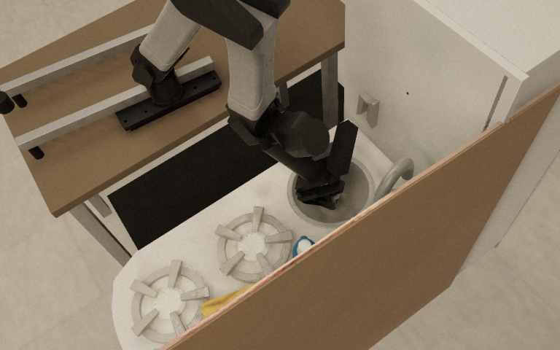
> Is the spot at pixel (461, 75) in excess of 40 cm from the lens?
Yes
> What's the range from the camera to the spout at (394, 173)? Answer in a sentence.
I'd estimate 76 cm.
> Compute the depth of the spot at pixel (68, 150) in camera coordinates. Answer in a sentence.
The camera is 93 cm from the spot at pixel (68, 150).
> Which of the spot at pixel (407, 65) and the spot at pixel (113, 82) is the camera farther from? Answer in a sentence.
The spot at pixel (113, 82) is farther.
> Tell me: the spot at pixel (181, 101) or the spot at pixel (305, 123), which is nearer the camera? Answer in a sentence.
The spot at pixel (305, 123) is closer to the camera.
